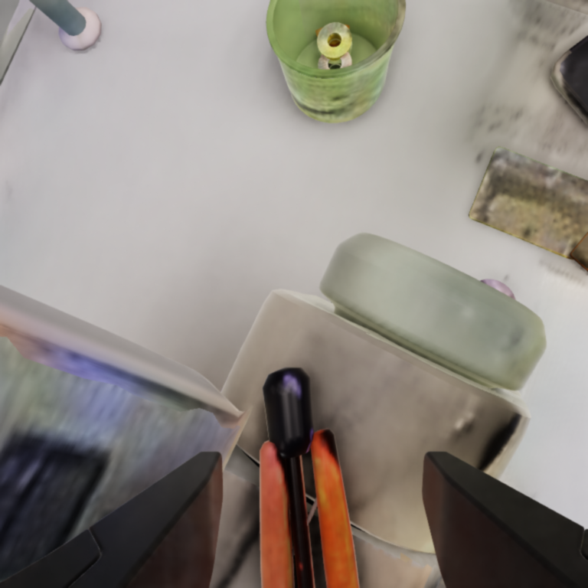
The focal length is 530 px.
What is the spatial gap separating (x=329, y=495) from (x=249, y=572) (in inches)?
1.42

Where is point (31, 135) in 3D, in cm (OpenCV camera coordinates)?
(-19.8, -12.0, 39.8)

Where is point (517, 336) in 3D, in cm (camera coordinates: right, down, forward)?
(6.7, 1.3, 15.7)

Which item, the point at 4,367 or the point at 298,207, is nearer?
the point at 4,367

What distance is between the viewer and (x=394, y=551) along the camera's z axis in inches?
5.55

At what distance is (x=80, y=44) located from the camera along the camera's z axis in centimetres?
38.4

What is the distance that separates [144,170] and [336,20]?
16.8cm

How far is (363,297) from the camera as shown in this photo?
0.160 metres

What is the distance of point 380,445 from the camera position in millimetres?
135

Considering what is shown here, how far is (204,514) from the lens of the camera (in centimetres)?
8.4

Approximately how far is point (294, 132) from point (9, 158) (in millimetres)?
220

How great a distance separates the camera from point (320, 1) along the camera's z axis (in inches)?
13.18

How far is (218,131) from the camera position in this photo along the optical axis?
1.227ft

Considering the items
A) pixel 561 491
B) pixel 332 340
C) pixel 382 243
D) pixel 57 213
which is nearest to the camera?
pixel 332 340

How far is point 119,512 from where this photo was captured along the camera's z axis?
0.073m
